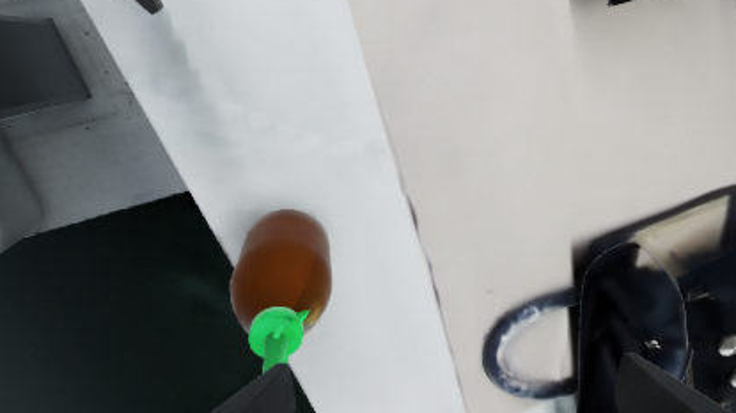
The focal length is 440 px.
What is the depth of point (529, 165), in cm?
36.0
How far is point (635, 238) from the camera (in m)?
0.41
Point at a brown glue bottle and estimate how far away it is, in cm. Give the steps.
Location: (289, 257)
Opposite edges: (232, 272), (331, 272)
Size in pixels = 331 - 232 = 99 px
Actual size ≈ 5.7 cm
Depth = focal length × actual size / size in pixels = 440 × 5.7 / 99 = 25.3 cm
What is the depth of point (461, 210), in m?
0.36
